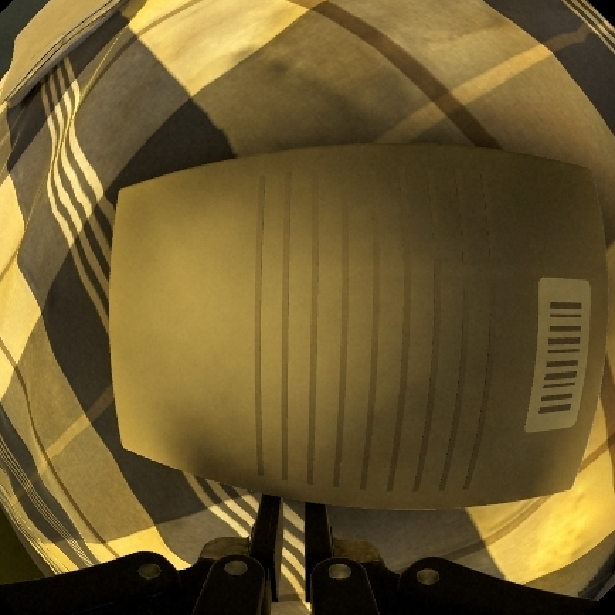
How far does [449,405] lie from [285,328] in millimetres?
48

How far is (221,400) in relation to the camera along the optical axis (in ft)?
0.261

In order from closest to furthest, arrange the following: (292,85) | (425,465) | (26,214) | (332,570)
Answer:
(332,570) < (425,465) < (292,85) < (26,214)

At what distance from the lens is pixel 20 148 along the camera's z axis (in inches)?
5.22

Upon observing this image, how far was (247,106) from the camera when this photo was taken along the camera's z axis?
94 mm

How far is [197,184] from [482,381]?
0.100 meters

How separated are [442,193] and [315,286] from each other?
42mm

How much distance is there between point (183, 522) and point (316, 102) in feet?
0.667

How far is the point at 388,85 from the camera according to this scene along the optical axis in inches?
3.10

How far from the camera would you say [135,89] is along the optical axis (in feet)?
0.320

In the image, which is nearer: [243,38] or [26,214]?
[243,38]

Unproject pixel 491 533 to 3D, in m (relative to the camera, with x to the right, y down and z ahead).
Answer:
(0.076, 0.093, 0.076)

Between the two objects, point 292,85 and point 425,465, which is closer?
point 425,465

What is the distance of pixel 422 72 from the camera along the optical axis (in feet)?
0.247

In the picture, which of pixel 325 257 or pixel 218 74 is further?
pixel 218 74

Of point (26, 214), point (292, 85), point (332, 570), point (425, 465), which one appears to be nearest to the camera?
point (332, 570)

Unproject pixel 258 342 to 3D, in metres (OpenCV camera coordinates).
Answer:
(-0.013, 0.009, 0.076)

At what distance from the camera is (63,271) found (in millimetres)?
122

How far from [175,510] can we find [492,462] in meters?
0.147

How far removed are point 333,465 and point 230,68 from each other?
156 millimetres

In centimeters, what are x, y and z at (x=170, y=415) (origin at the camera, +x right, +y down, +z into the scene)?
(-4.5, 3.6, 8.4)

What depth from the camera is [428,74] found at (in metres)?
0.075

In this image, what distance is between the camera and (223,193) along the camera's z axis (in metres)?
0.079
